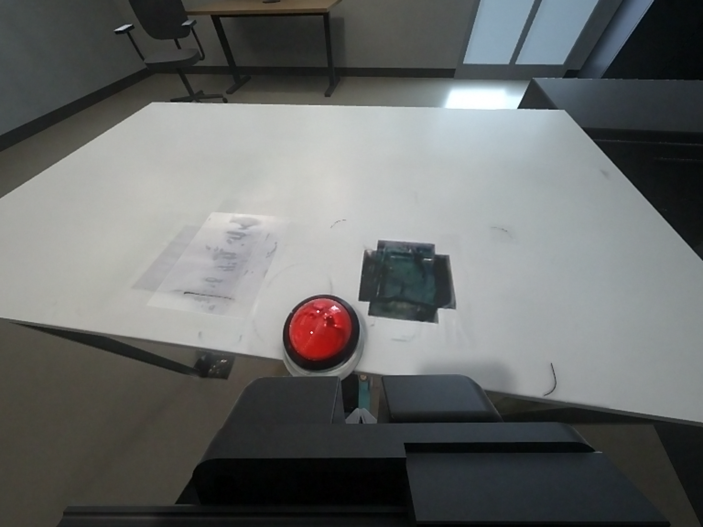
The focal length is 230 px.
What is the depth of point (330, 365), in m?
0.274
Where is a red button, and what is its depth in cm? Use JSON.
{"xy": [330, 347], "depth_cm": 27.2}
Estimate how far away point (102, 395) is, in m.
0.965
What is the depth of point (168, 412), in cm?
92.2
